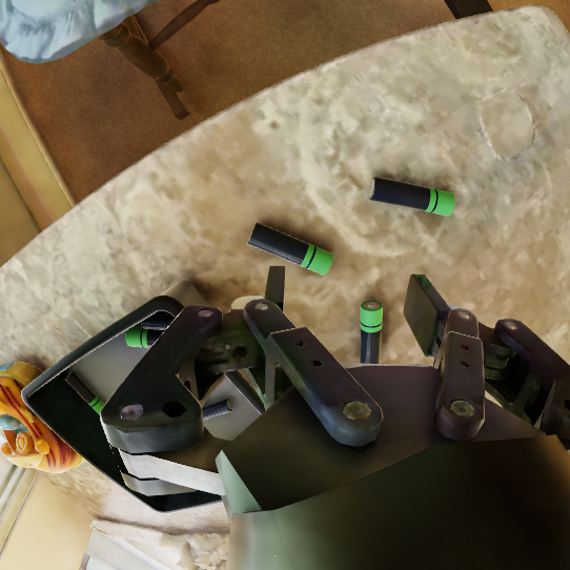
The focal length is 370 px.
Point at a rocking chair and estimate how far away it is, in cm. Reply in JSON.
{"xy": [143, 52], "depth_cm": 39.3}
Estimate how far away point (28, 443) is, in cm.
25.5
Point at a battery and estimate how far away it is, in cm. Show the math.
Location: (289, 248)
Edge pixels: (251, 232), (331, 265)
Apparent size = sqrt((331 - 251)**2 + (265 - 232)**2) = 87 px
Physical size ~ 4.9 cm
Depth = focal length * physical size / apparent size = 370 * 4.9 / 87 = 20.8 cm
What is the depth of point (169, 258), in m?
0.23
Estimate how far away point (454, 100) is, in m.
0.18
